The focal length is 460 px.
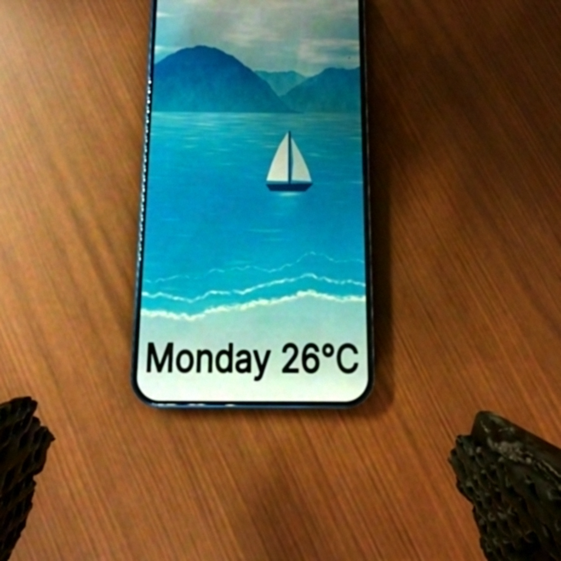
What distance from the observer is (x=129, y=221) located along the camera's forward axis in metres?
0.159

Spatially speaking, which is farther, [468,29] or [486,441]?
[468,29]

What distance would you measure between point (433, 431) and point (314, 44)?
141 millimetres

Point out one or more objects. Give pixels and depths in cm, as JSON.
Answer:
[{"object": "blue screen phone", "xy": [205, 335], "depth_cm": 14.6}]

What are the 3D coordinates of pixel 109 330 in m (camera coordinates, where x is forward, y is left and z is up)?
(0.153, 0.057, -0.017)

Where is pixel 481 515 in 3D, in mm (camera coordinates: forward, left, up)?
(88, -39, -45)

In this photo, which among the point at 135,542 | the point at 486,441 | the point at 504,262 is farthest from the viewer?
the point at 504,262

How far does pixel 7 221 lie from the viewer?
0.157m

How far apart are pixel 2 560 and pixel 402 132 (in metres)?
0.167

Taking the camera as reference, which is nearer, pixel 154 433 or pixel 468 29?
pixel 154 433

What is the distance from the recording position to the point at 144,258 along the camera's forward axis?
0.490ft

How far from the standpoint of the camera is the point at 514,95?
0.174 metres

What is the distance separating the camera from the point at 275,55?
0.162 meters

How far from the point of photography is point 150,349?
0.145 m

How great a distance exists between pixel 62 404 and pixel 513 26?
0.710ft

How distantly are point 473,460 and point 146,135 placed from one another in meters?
0.137

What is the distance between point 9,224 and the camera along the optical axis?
0.157 m

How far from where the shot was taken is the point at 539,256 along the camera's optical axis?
0.164m
